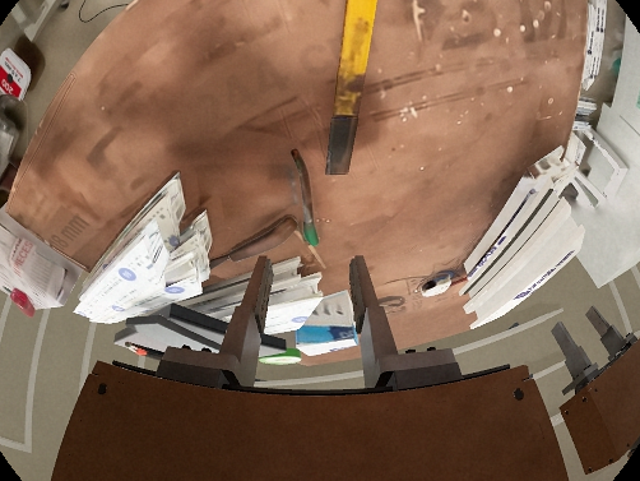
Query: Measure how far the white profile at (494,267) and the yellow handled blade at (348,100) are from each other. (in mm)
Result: 337 mm
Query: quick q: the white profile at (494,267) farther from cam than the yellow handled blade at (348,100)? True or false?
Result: true
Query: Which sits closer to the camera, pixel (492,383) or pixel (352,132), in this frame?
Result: pixel (492,383)
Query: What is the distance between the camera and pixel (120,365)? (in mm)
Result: 72 mm
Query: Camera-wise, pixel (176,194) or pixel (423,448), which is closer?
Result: pixel (423,448)
